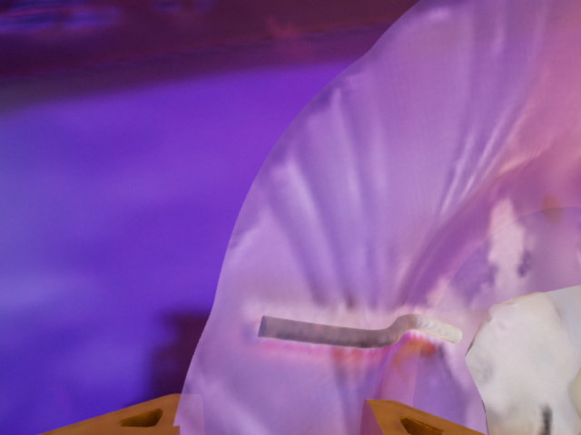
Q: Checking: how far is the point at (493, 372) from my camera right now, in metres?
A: 0.110
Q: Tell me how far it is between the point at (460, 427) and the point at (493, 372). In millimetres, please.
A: 37
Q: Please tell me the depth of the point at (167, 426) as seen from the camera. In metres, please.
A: 0.075
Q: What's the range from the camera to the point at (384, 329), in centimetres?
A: 9.6
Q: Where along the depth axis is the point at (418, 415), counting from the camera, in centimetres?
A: 8.1
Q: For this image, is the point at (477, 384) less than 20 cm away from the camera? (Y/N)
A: Y.
